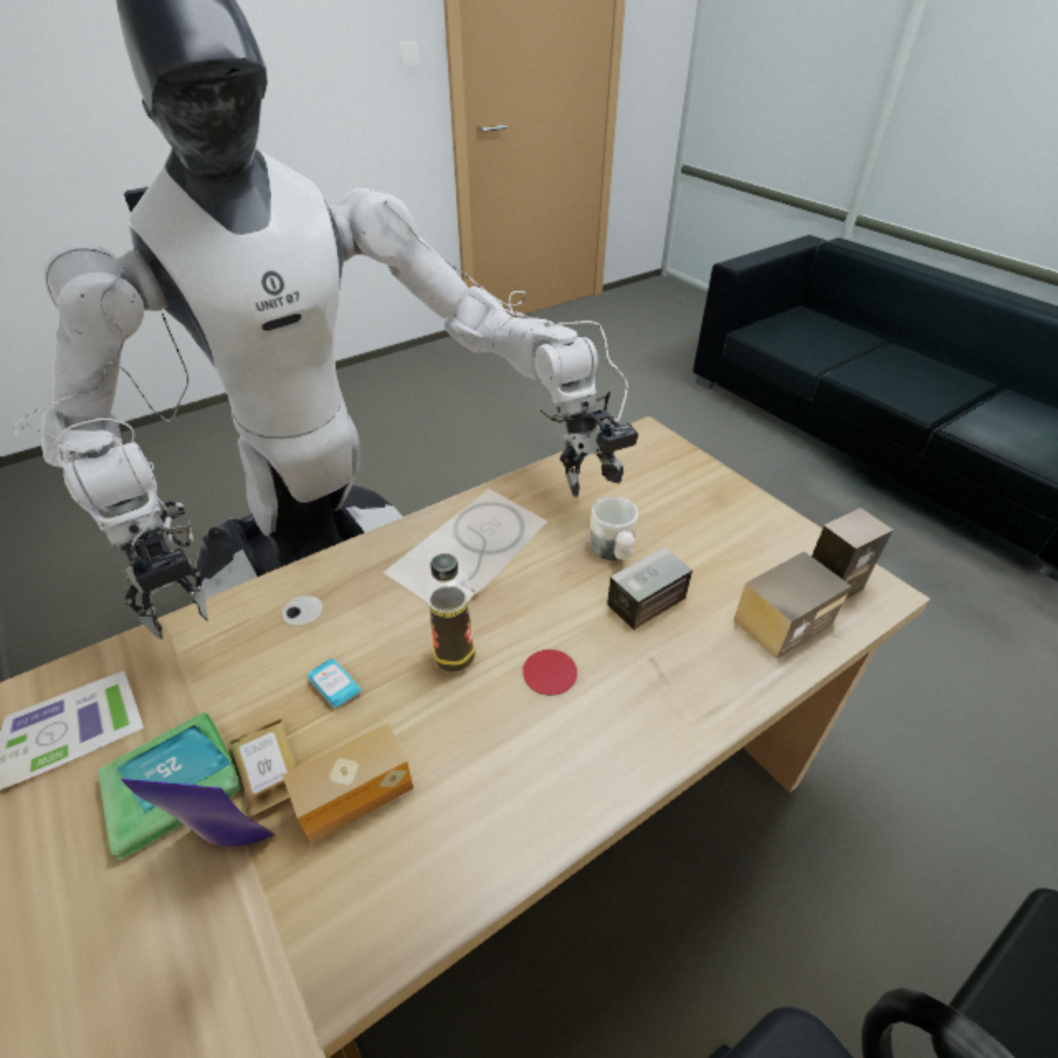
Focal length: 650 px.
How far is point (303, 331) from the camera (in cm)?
116.5
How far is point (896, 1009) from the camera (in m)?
0.928
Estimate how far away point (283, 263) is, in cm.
106.1
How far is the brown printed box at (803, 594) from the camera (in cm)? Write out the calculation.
Real size ≈ 18.4 cm
Edges: (744, 631), (836, 574)
Apparent size = √((836 - 744)² + (631 - 574)²) = 108 px
Distance from the camera = focal length · real size / apparent size = 650 · 18.4 / 108 = 110.7 cm
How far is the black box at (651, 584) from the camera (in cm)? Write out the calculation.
Real size ≈ 15.6 cm
Edges: (611, 609), (685, 565)
Apparent size = √((685 - 611)² + (609 - 565)²) = 86 px
Distance from the camera = focal length · real size / apparent size = 650 · 15.6 / 86 = 117.9 cm
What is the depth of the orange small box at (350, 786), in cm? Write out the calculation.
Real size ≈ 10.1 cm
Edges: (332, 750), (364, 814)
Apparent size = √((364 - 332)² + (814 - 750)²) = 72 px
Distance from the camera = focal length · real size / apparent size = 650 · 10.1 / 72 = 91.2 cm
